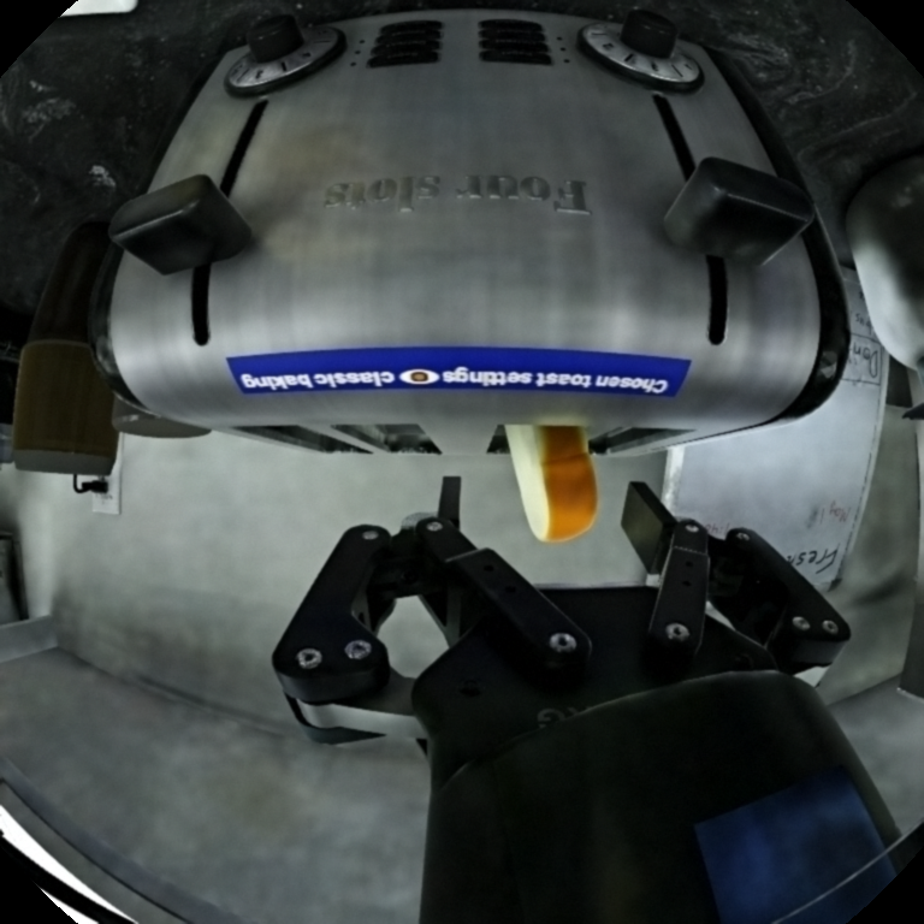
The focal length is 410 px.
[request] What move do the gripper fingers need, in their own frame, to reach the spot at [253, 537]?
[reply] left: 26.5 centimetres / down: 15.0 centimetres / forward: 18.3 centimetres
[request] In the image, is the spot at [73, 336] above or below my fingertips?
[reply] above
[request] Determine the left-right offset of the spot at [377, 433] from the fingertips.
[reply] left: 9.1 centimetres
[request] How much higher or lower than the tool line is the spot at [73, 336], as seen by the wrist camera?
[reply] up: 8.9 centimetres
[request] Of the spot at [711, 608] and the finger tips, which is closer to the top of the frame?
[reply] the finger tips
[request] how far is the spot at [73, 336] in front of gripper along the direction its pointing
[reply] 5.8 centimetres
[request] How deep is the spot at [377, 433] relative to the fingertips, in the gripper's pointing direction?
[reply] 9.0 centimetres
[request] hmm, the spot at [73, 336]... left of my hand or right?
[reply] left
